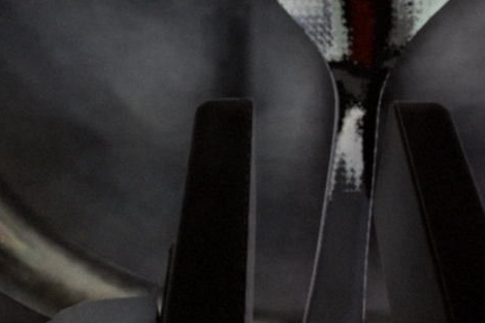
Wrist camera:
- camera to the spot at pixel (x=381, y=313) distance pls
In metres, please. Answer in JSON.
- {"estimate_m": 0.135}
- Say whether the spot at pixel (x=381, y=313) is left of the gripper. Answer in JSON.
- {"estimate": false}
